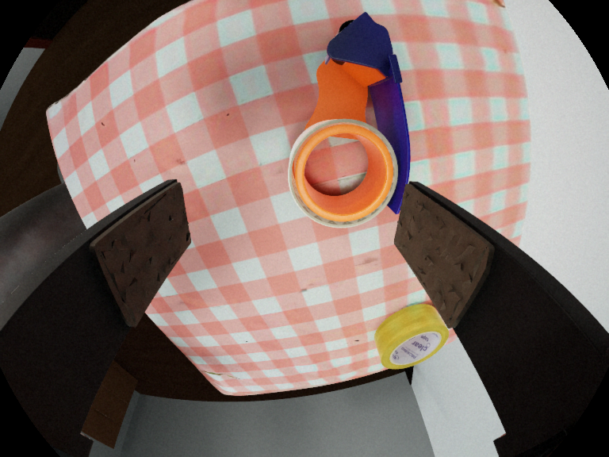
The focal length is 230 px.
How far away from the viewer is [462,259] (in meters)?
0.045

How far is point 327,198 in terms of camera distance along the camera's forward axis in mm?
201

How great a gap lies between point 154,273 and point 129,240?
1.5 centimetres

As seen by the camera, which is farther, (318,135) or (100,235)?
(318,135)

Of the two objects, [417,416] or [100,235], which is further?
[417,416]

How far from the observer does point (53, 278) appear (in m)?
0.022

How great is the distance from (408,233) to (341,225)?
101 millimetres

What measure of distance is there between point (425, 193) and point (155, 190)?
0.085m

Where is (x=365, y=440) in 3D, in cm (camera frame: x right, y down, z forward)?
(45.7, 157.7, 115.3)

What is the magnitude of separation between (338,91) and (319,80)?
0.063 ft

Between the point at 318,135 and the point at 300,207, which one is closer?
the point at 318,135

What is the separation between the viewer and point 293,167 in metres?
0.197

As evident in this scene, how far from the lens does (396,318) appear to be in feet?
0.927

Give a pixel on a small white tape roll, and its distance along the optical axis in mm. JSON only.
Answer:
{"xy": [300, 141], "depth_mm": 145}

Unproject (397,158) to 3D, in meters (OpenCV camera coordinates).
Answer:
(0.070, -0.052, 0.157)

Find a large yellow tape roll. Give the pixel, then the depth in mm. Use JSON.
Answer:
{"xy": [409, 351], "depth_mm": 309}

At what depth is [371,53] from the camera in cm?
11.2

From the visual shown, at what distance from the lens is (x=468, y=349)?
40mm

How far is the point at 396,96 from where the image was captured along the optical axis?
12.6cm
